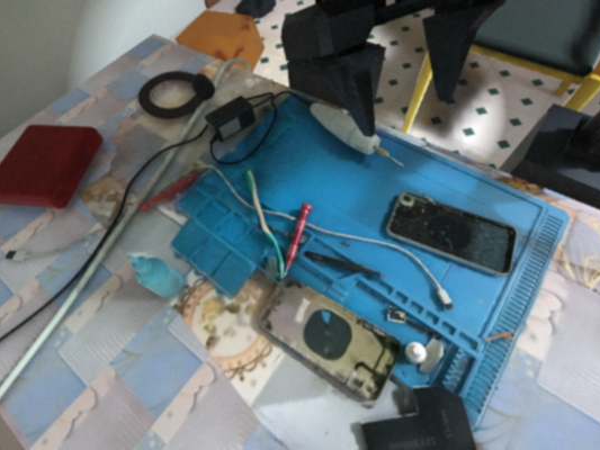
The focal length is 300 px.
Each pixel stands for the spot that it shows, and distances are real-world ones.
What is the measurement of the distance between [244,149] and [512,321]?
0.421m

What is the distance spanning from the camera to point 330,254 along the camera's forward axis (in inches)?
15.34

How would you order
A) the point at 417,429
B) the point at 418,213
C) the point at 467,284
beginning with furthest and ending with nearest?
1. the point at 418,213
2. the point at 467,284
3. the point at 417,429

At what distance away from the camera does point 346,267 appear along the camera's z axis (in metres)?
0.372

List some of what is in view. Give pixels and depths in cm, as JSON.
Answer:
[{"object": "dark red case", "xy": [36, 167], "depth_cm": 44.0}, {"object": "black power cable", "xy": [214, 140], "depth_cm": 47.3}, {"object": "gold phone back housing", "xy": [370, 363], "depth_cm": 32.3}]

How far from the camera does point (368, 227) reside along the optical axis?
0.406m

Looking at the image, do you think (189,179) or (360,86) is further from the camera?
(189,179)

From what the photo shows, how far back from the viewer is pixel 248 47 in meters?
1.290

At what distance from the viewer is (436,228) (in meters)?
0.398

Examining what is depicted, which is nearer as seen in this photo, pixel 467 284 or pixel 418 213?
pixel 467 284

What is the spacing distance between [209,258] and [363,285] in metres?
0.198

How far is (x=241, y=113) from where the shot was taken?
0.477 metres

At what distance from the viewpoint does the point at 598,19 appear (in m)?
1.002

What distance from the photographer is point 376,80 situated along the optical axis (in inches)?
25.51

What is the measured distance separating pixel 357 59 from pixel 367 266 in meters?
0.246

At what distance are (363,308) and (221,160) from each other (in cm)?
30.5

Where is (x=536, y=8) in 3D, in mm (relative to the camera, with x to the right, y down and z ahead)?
(797, -734, 1050)

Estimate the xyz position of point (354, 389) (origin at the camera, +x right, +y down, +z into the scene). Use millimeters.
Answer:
(55, 169, 309)
